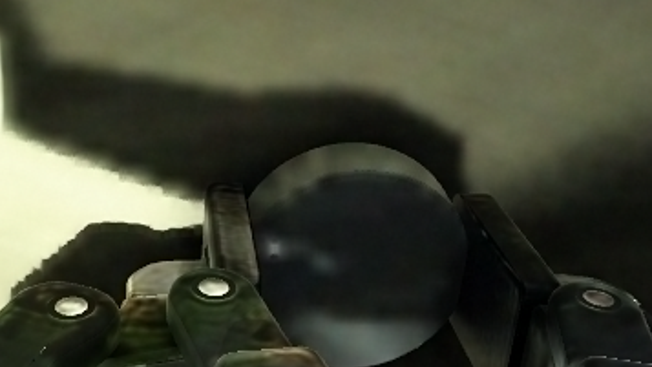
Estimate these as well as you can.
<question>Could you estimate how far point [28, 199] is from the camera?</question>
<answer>166 millimetres</answer>
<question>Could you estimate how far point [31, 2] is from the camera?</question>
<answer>153 millimetres</answer>
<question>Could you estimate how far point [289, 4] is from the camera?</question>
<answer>160 millimetres</answer>
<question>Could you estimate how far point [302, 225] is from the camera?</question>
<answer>160 millimetres</answer>
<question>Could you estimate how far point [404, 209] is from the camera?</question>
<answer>161 millimetres</answer>
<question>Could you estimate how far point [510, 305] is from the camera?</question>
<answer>146 millimetres</answer>
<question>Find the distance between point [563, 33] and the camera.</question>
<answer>170 millimetres</answer>
